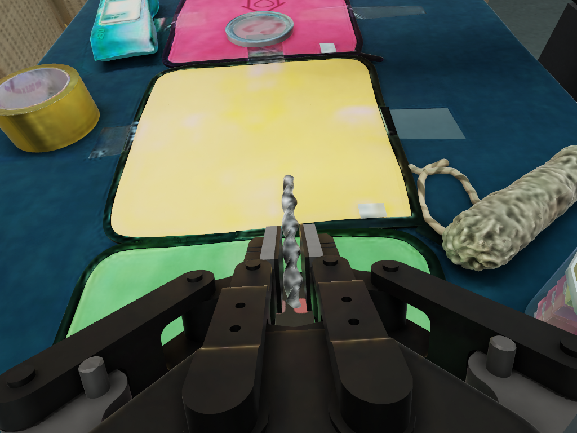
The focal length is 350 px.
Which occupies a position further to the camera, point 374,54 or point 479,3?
point 479,3

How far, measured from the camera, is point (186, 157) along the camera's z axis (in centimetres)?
37.5

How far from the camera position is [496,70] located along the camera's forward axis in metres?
0.450

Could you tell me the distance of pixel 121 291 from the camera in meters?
0.282

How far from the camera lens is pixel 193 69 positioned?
486mm

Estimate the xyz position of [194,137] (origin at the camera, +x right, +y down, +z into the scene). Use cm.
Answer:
(-10.6, -8.8, 39.5)

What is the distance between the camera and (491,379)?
0.249ft

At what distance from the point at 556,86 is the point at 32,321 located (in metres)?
0.592

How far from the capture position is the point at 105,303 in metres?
0.276

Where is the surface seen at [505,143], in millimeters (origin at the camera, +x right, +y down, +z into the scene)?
(226, -76, 367)

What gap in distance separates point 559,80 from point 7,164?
31.65 inches

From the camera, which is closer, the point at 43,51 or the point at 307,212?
the point at 307,212

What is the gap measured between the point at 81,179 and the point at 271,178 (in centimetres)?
20.0

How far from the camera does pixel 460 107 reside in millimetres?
407

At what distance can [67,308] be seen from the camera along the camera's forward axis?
0.274m

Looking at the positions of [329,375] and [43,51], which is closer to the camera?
[329,375]
